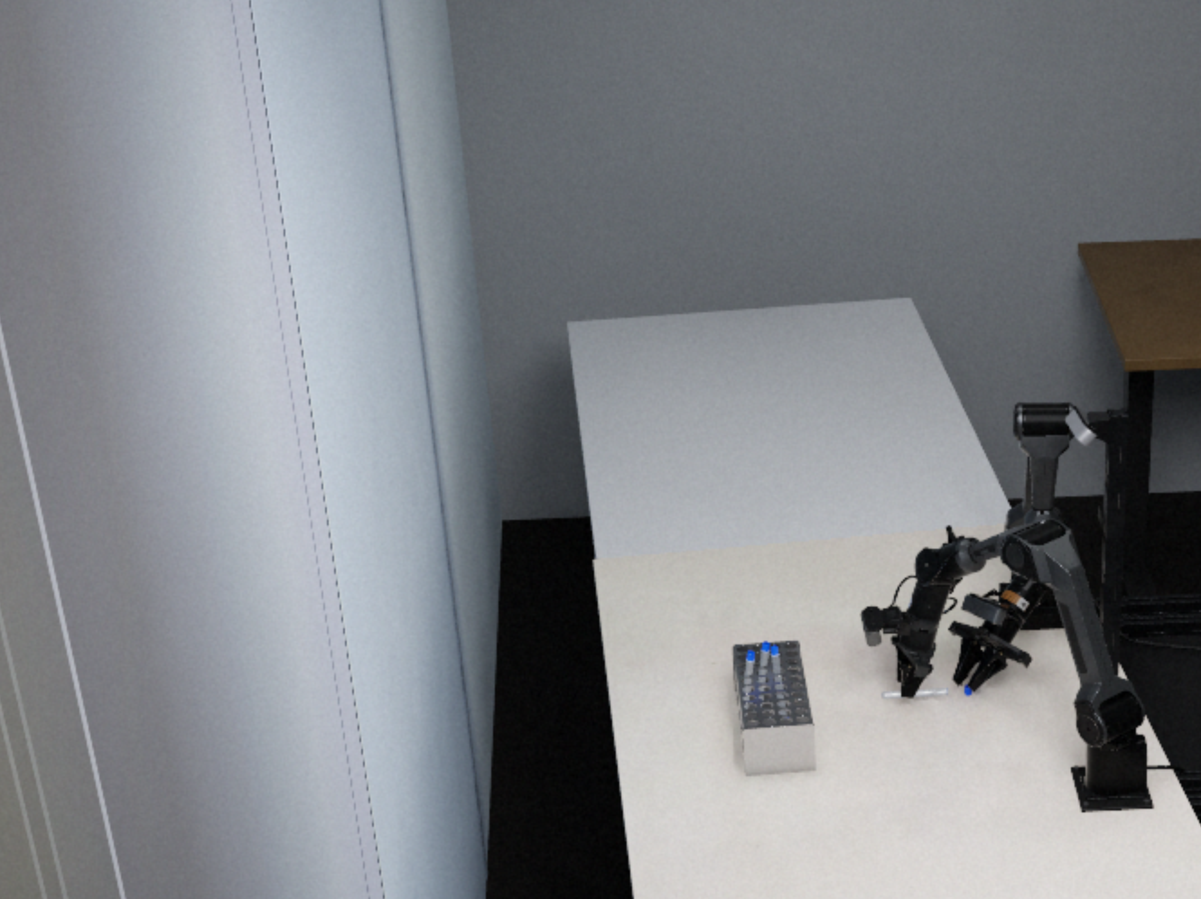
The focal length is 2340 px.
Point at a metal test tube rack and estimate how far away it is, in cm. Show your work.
Pixel: (795, 751)
Edge pixels: (738, 712), (808, 703)
Size in pixels = √((808 − 738)² + (712 − 703)²) = 71 px
Physical size ≈ 11.1 cm
Depth = focal length × physical size / size in pixels = 2340 × 11.1 / 71 = 365.8 cm
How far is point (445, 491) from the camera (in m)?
4.409
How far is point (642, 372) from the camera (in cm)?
510.9
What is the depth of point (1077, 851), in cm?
349.7
